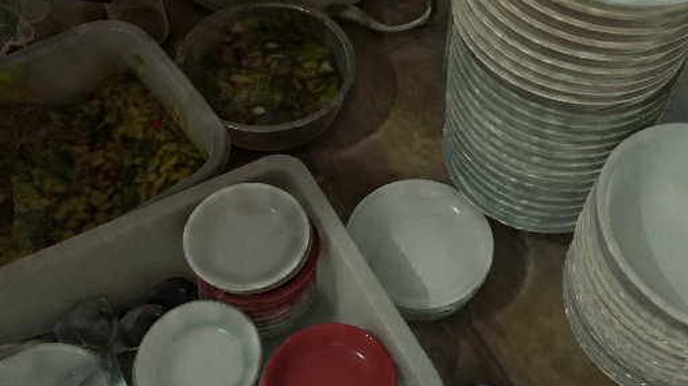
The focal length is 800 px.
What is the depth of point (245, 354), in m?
0.598
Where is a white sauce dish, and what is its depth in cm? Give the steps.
Position in the image: (251, 217)
Edges: (183, 236), (309, 236)
Size in the image = 309 - 183 = 126 px
Actual size ≈ 9.5 cm
Depth = focal length · actual size / size in the image = 800 · 9.5 / 126 = 60.3 cm
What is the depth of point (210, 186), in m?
0.628
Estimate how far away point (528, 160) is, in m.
0.604
